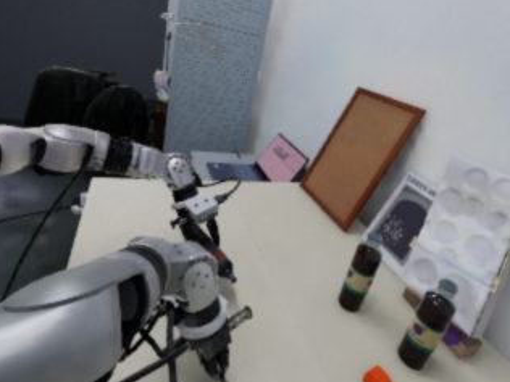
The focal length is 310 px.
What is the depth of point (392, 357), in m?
0.569
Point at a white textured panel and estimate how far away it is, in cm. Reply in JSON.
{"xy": [499, 213], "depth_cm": 59.1}
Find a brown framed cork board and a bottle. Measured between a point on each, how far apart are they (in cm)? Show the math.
Brown framed cork board: at (336, 179), depth ≈ 103.3 cm
Bottle: at (422, 345), depth ≈ 53.2 cm
Difference in the image plane ≈ 25.2 cm
Depth difference = 103.3 - 53.2 = 50.1 cm
Distance = sqrt(difference in the image plane^2 + depth difference^2) = sqrt(25.2^2 + 50.1^2) = 56.1 cm
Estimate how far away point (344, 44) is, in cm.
124.2
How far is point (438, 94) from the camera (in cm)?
83.4
